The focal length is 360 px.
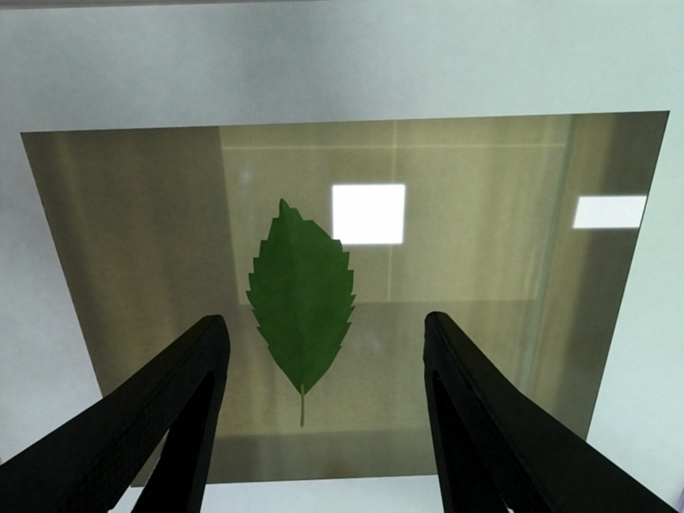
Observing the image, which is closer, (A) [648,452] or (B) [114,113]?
(B) [114,113]

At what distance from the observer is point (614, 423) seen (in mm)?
151

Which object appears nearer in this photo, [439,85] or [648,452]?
[439,85]

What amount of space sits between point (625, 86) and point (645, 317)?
0.083 m

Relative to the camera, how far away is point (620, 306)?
133 mm

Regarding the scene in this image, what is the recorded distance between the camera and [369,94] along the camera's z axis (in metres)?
0.107

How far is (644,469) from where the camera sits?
16.0 centimetres

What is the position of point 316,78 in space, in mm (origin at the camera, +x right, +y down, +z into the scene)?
(-7, -52, 106)

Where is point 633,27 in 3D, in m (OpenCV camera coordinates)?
(0.083, -0.065, 0.103)

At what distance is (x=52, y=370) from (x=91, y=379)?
1.4 centimetres

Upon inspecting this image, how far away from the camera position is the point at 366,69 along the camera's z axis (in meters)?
0.105

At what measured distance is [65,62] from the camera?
0.103 meters

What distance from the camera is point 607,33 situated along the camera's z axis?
10.3cm

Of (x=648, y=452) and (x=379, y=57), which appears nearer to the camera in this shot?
(x=379, y=57)

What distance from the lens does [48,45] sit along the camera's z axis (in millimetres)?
101

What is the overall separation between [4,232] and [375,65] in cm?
13.1

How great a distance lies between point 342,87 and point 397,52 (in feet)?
0.061
